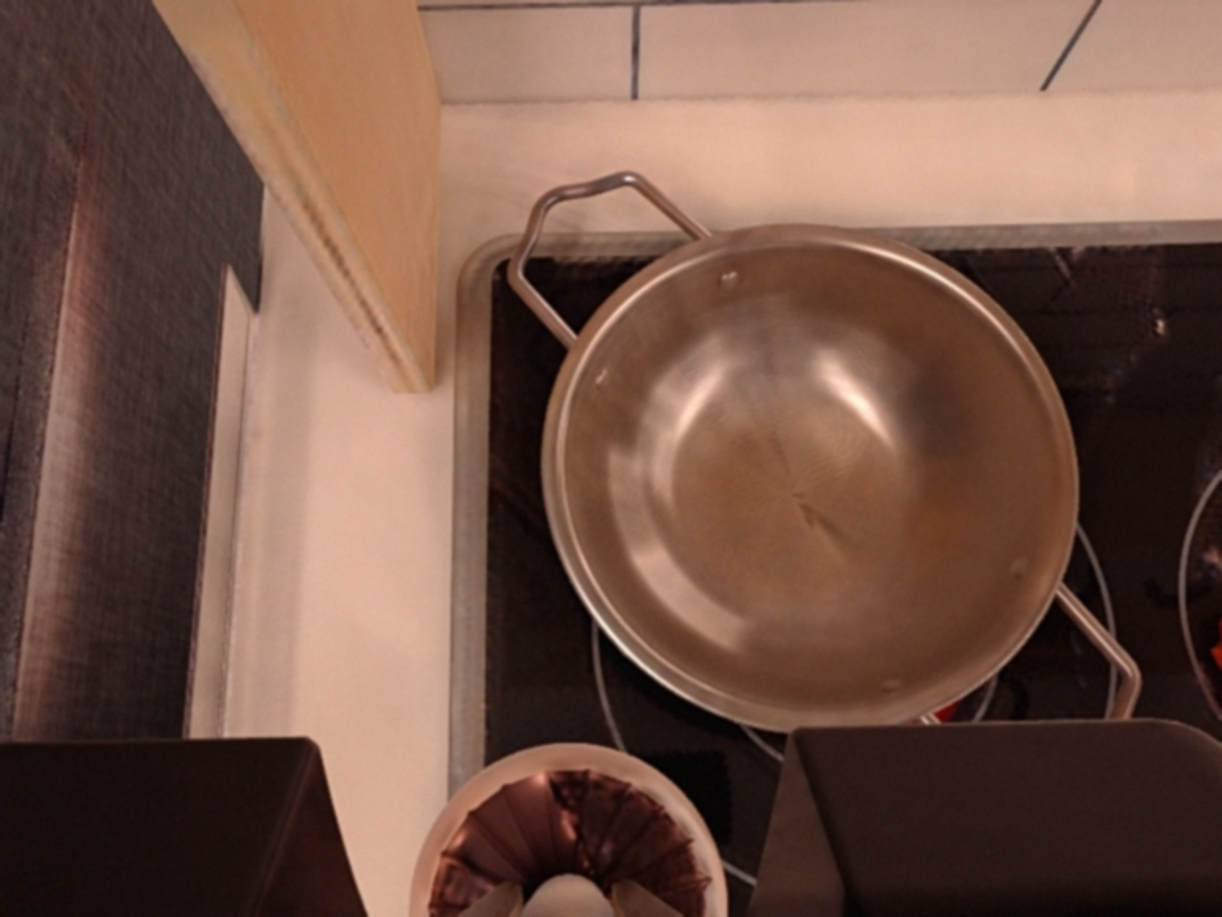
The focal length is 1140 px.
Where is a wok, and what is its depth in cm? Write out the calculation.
Location: (880, 558)
Opposite edges: (544, 499), (1065, 413)
Size in the image = √((1065 − 544)² + (499 − 413)²) = 528 px
True size ≈ 10.0 cm
Distance = focal length × true size ÷ size in the image = 1140 × 10.0 ÷ 528 = 21.6 cm
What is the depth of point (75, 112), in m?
0.350
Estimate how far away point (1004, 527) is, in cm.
22.4
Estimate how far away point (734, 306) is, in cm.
24.2
